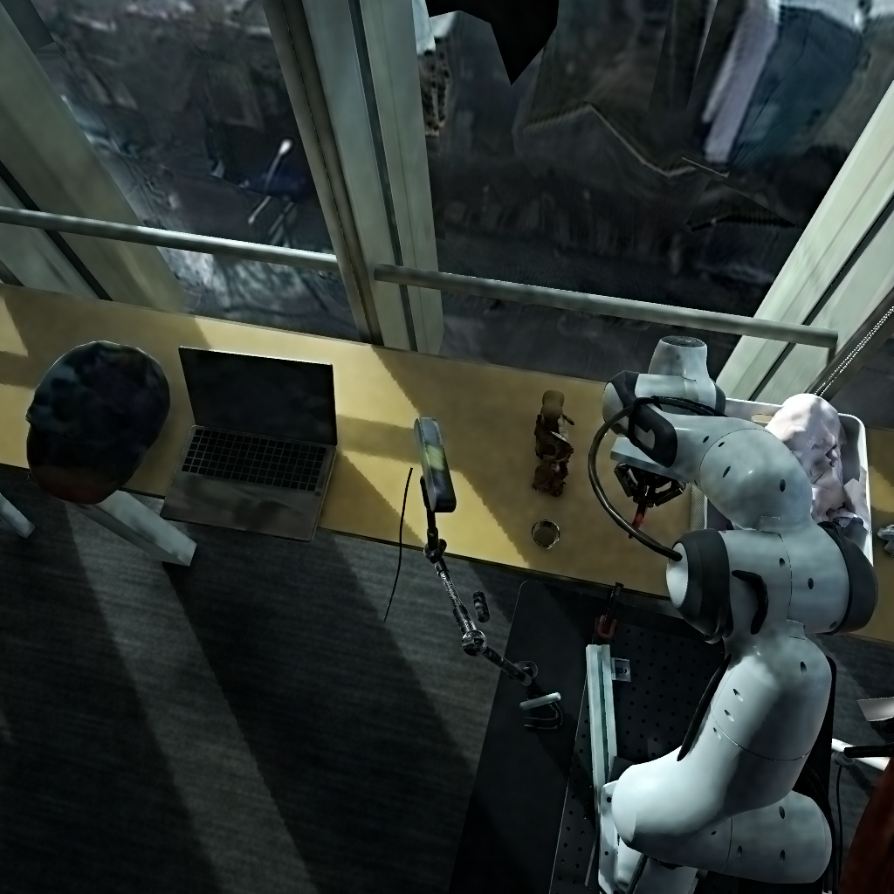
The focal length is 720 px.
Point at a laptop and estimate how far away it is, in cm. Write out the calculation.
Pixel: (277, 418)
Edge pixels: (242, 532), (262, 355)
Size in pixels = sqrt((262 - 242)**2 + (532 - 355)**2) = 178 px
Actual size ~ 37.0 cm
Depth = focal length * actual size / size in pixels = 720 * 37.0 / 178 = 149.7 cm
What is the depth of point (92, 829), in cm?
197.8
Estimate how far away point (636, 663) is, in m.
1.35
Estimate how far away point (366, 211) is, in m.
1.43
